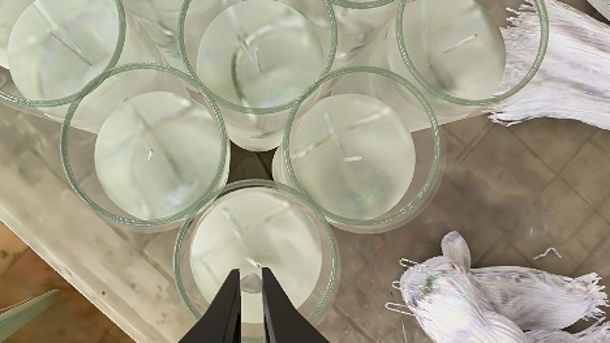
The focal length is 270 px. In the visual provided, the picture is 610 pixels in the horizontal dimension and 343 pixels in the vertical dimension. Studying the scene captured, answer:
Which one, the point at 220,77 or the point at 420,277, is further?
the point at 420,277

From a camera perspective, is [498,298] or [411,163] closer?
[411,163]

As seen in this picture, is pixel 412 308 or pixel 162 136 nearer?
pixel 162 136

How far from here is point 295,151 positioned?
156mm

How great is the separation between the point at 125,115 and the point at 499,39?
22.2cm

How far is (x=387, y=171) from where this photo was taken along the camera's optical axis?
0.170 metres

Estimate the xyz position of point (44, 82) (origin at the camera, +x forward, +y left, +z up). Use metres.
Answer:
(0.135, 0.147, 0.050)

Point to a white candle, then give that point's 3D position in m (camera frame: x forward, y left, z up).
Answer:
[111,174], at (0.139, 0.110, -0.001)

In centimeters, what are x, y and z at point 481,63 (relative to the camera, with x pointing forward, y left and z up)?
(18.6, -10.3, 6.5)

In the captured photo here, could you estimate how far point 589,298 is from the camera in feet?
1.012

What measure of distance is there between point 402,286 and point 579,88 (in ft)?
0.831

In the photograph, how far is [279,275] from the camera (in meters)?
0.158

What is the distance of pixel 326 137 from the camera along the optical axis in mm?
167

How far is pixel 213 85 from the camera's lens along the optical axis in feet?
0.498

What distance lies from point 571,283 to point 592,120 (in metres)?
0.161

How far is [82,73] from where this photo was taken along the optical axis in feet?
0.478

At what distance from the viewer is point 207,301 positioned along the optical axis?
0.466ft

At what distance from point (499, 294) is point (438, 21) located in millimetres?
257
